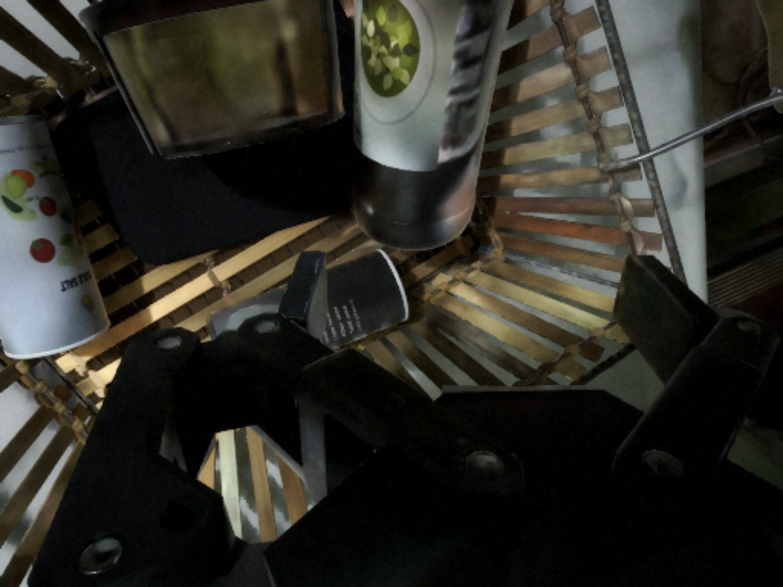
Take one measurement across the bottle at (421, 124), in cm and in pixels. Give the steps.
Actual size ≈ 5.5 cm
Edges: (353, 124), (486, 125)
Apparent size = √((486 - 353)² + (125 - 124)²) = 133 px
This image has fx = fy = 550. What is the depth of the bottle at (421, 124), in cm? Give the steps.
Depth = focal length × actual size / apparent size = 550 × 5.5 / 133 = 22.7 cm
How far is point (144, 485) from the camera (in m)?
0.077
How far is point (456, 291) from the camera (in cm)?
30.8
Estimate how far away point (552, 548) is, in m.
0.073
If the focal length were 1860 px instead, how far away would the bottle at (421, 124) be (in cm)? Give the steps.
Depth = focal length × actual size / apparent size = 1860 × 5.5 / 133 = 76.9 cm
